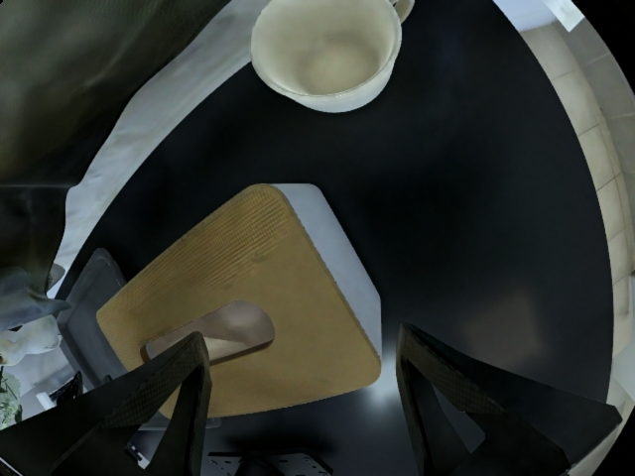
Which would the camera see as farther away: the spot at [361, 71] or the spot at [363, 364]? The spot at [361, 71].
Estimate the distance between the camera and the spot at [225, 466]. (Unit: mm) The camera is 301 mm from the spot at [225, 466].
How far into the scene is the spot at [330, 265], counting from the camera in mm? Around 136 mm.
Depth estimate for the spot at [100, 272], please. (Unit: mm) 293 mm, roughly.
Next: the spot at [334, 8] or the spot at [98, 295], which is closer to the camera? Closer: the spot at [334, 8]
